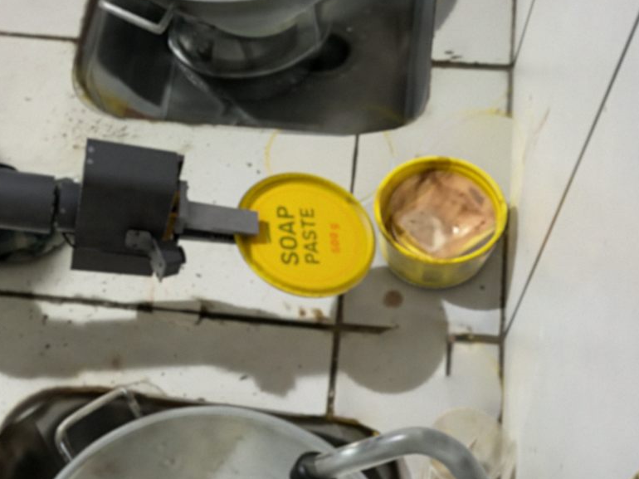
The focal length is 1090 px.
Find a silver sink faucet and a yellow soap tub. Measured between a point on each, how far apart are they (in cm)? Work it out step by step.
Silver sink faucet: at (316, 471), depth ≈ 63.8 cm
Yellow soap tub: at (459, 204), depth ≈ 104.6 cm
Offset in the image plane ≈ 26.0 cm
Depth offset = 104.6 - 63.8 = 40.8 cm
Total distance = √(offset in the image plane² + depth offset²) = √(26.0² + 40.8²) = 48.4 cm
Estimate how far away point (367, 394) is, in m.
1.00
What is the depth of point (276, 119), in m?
1.32
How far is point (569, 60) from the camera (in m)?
0.86
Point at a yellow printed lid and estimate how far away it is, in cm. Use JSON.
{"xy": [315, 260], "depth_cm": 93.3}
